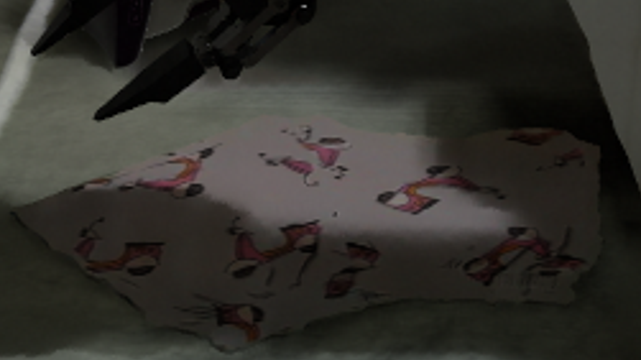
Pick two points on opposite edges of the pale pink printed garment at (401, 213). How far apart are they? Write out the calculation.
True span ≈ 37.4 cm
Opposite edges: (66, 259), (600, 186)
Span in pixels = √((600 − 66)² + (259 − 186)²) = 539 px
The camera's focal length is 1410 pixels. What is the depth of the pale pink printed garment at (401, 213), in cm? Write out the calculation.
Depth = focal length × true span ÷ span in pixels = 1410 × 37.4 ÷ 539 = 97.8 cm
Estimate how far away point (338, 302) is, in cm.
87.0
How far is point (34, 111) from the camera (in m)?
1.128
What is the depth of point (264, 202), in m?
0.978
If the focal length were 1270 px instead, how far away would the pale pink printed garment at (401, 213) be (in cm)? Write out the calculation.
Depth = focal length × true span ÷ span in pixels = 1270 × 37.4 ÷ 539 = 88.1 cm
